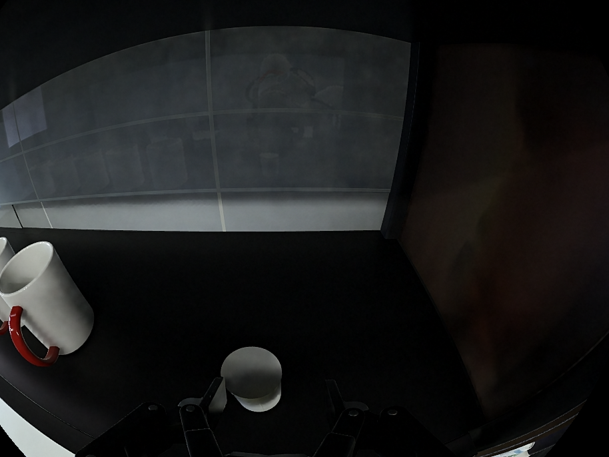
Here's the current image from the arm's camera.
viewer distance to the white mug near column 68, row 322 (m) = 0.155
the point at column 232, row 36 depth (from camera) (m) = 0.214
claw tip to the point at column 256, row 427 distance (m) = 0.050
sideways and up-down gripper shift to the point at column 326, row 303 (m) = right by 0.051, up by 0.037
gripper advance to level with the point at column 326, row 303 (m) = 0.108
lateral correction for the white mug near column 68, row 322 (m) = left by 0.207
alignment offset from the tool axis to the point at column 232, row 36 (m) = left by 0.051, up by 0.323
